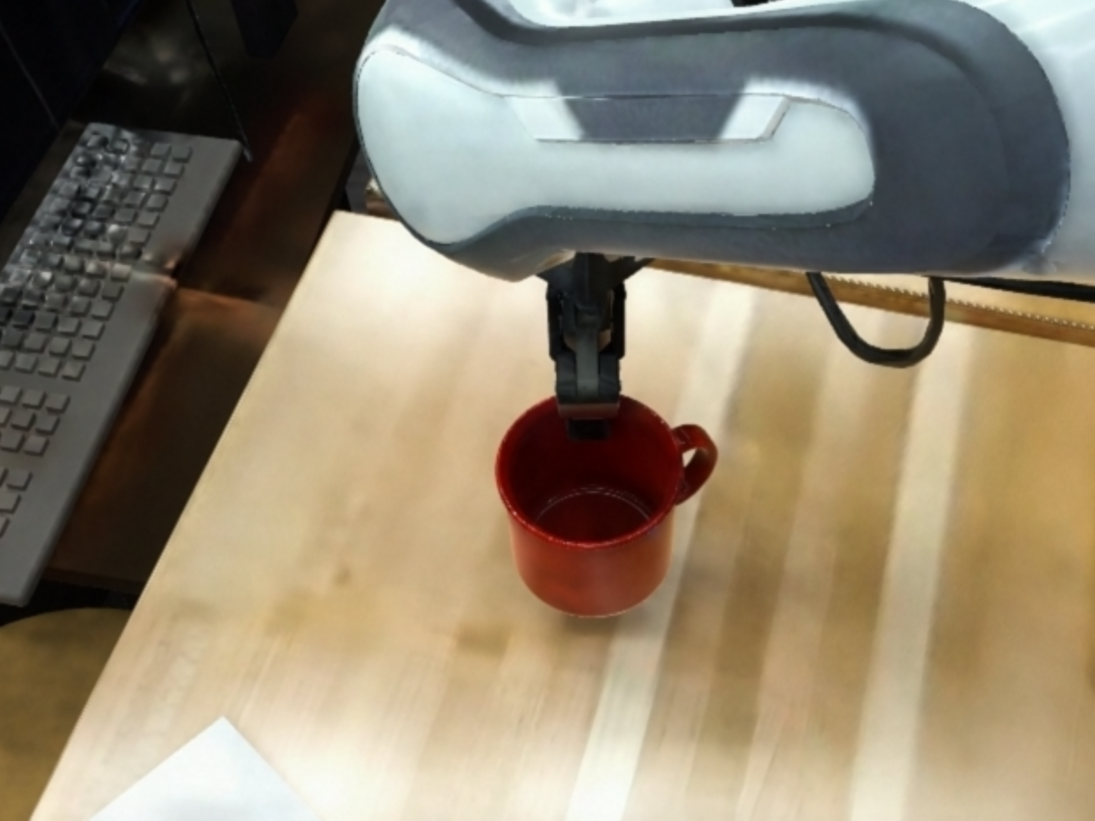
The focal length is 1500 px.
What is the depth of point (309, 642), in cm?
79.1
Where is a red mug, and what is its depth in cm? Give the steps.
Pixel: (586, 567)
Edge pixels: (541, 601), (633, 398)
Apparent size = sqrt((633 - 541)^2 + (601 - 398)^2) = 223 px
Physical size ≈ 11.0 cm
Distance = focal length * physical size / apparent size = 1500 * 11.0 / 223 = 74.0 cm
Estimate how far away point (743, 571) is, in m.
0.80
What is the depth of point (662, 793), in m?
0.73
